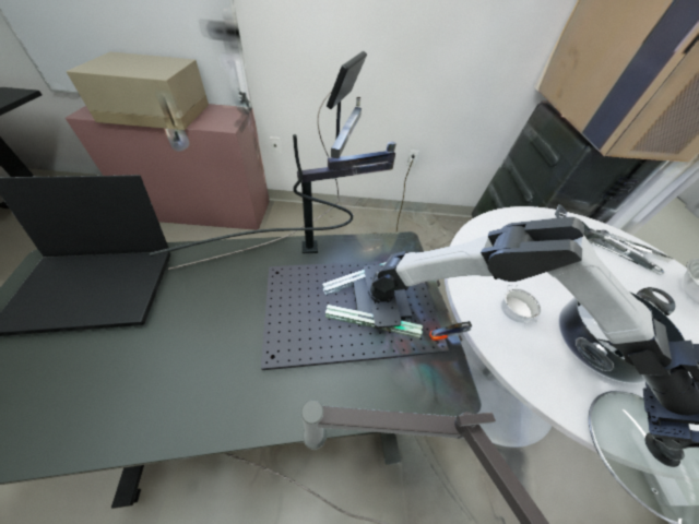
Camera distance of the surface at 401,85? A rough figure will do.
Approx. 162 cm
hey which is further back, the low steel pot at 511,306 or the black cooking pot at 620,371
The low steel pot
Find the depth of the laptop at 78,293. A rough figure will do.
Approx. 75 cm
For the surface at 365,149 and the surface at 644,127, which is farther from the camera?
The surface at 365,149
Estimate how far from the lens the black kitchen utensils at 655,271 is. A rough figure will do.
Approx. 98 cm
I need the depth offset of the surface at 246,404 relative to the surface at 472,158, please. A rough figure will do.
Approx. -131 cm
